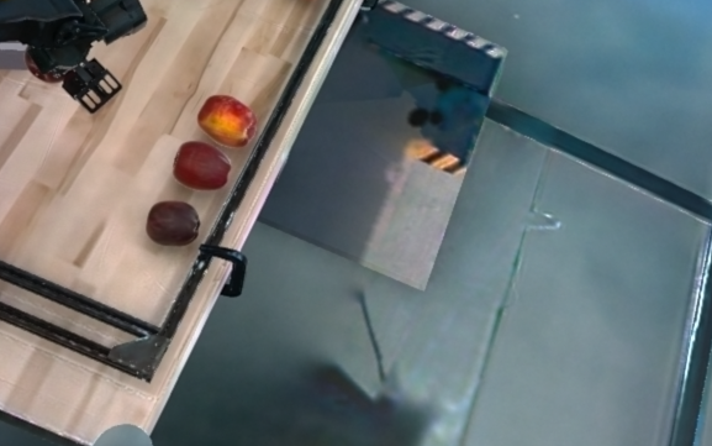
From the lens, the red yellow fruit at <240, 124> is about 1.71 m away.
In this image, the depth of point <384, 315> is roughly 2.67 m.
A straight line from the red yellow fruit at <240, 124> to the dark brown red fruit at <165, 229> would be 0.22 m long.
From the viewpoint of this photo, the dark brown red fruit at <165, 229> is 1.59 m away.
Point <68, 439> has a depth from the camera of 1.45 m.
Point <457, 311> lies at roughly 2.72 m from the camera.
